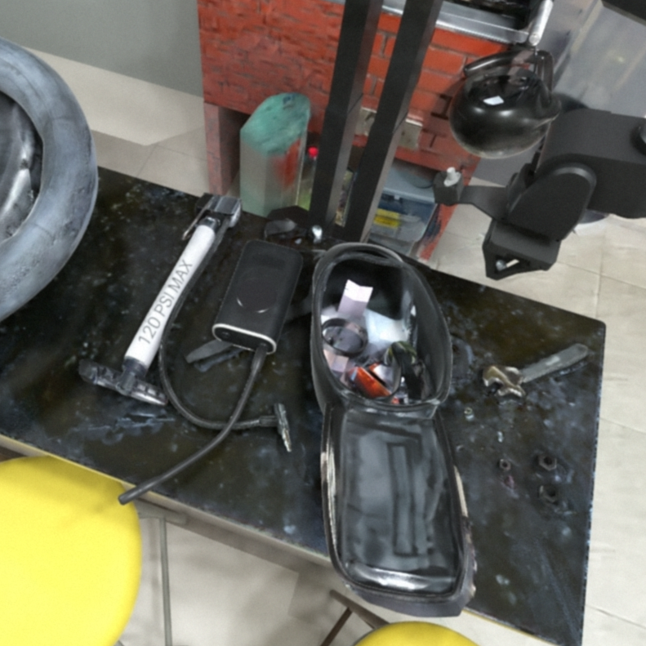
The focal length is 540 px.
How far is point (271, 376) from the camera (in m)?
0.651
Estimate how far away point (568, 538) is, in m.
0.581
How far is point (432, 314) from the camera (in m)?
0.574
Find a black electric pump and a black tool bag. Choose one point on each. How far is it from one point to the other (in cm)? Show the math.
Black electric pump: at (275, 280), depth ≈ 66.0 cm
Black tool bag: at (376, 484), depth ≈ 50.4 cm
Offset across the image ≈ 23.0 cm
Depth offset = 66.0 - 50.4 = 15.6 cm
Straight-line distance = √(offset across the image² + depth offset²) = √(23.0² + 15.6²) = 27.8 cm
